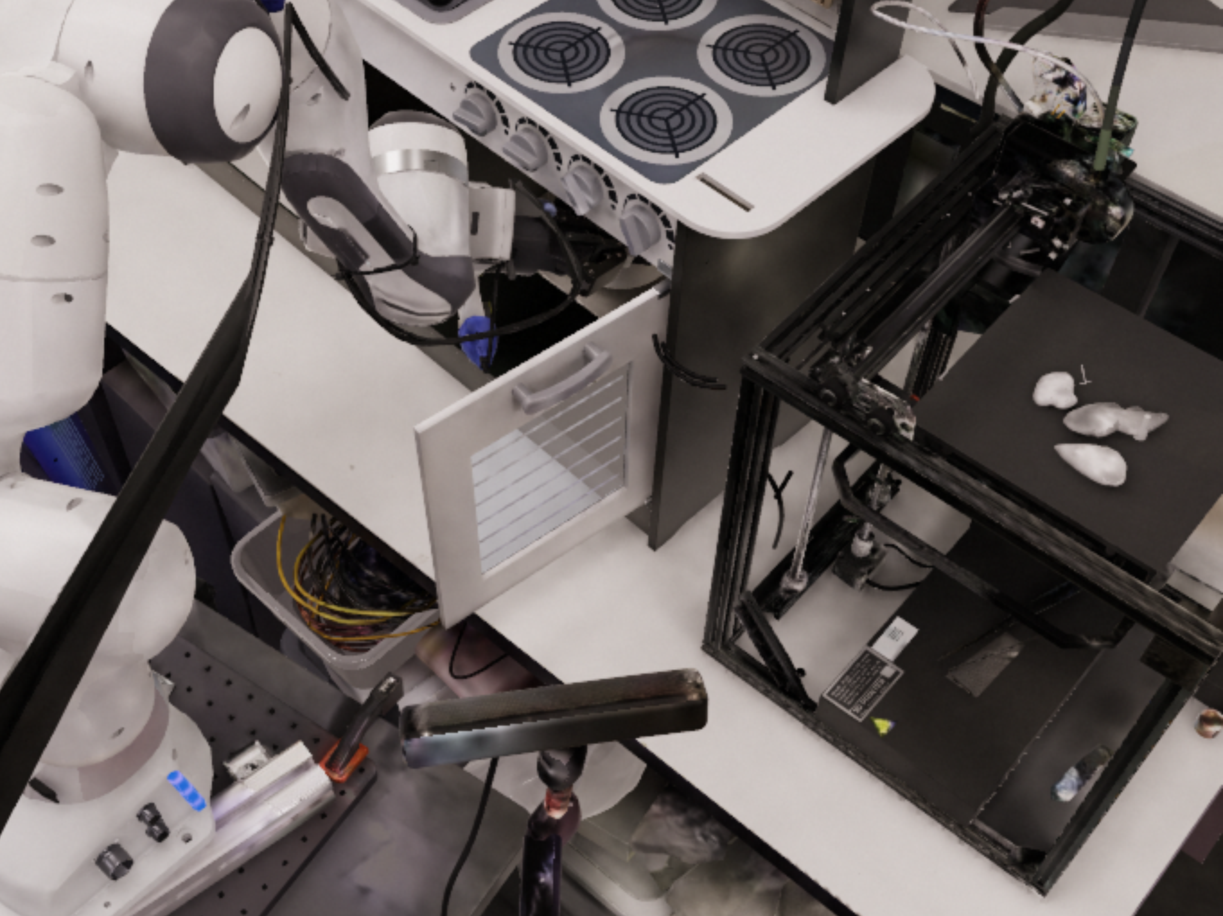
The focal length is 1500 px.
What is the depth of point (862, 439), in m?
1.188
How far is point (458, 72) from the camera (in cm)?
142.4
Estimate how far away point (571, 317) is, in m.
1.793
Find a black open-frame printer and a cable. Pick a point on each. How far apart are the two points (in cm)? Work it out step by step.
Black open-frame printer: pixel (1087, 748), depth ≈ 151.5 cm
Cable: pixel (356, 584), depth ≈ 203.9 cm
Difference across the image ≈ 81.2 cm
Depth difference = 203.9 − 151.5 = 52.4 cm
Distance = √(difference across the image² + depth difference²) = √(81.2² + 52.4²) = 96.6 cm
